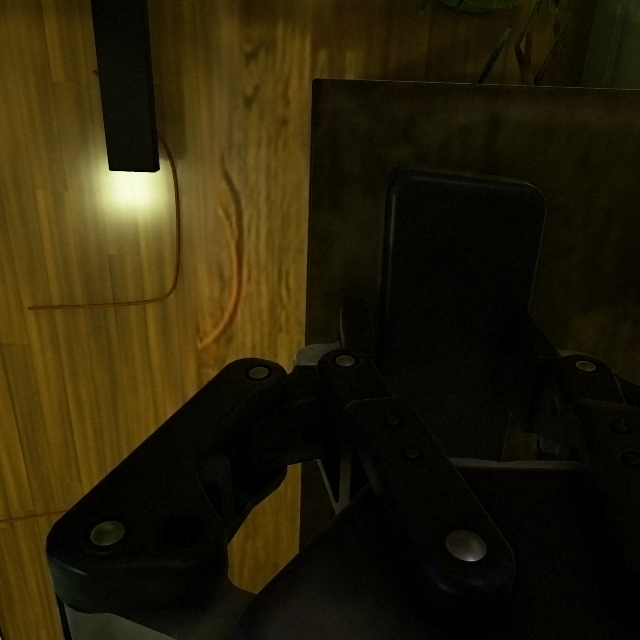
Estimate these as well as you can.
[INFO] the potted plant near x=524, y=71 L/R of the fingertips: Right.
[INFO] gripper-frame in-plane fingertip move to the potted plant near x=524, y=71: Right by 12.8 cm, up by 6.3 cm.
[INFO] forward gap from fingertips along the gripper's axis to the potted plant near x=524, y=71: 34.6 cm.
